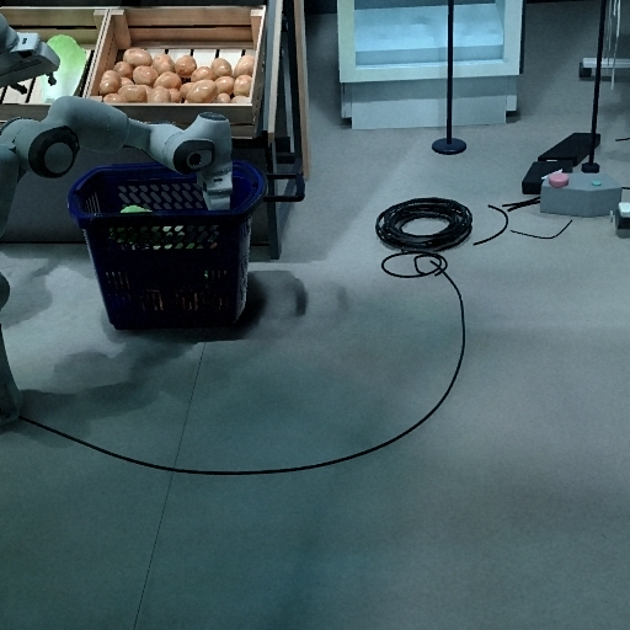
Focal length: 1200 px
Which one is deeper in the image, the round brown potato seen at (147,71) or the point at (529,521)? The round brown potato seen at (147,71), I'd say.
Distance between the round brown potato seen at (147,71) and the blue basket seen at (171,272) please My estimate is 0.62 m.
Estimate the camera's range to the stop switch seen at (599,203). Looks like 3.51 m.
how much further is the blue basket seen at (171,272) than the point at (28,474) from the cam Depth difference is 0.40 m.
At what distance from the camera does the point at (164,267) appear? It's about 2.96 m away.
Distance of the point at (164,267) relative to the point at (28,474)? Roughly 0.65 m.
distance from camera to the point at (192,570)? Around 2.29 m.
